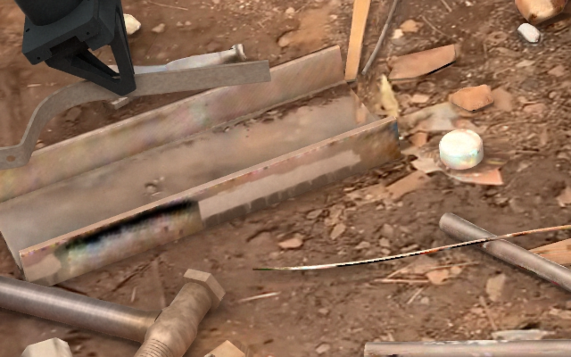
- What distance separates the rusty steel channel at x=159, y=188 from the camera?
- 1.89 meters
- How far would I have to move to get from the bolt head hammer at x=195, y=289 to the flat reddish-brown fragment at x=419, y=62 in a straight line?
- 0.34 meters
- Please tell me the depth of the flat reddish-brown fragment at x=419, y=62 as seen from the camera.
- 1.98 meters
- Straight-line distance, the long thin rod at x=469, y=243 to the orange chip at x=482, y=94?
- 0.20 meters
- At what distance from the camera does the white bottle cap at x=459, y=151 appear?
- 1.86 meters
